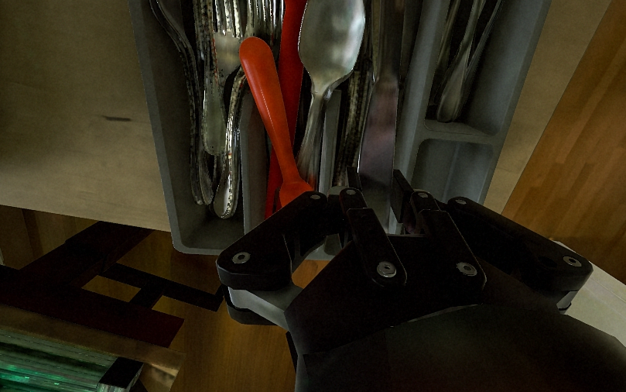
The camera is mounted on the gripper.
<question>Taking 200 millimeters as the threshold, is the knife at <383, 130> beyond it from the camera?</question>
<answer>No</answer>
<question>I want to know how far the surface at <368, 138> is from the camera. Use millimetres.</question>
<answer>About 146 millimeters</answer>
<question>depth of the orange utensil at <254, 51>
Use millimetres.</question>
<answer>About 162 millimeters</answer>
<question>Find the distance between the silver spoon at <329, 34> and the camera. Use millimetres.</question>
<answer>About 162 millimeters</answer>
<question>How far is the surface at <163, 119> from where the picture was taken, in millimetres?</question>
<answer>About 184 millimeters</answer>
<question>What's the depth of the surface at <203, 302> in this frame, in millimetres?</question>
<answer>About 1401 millimeters</answer>
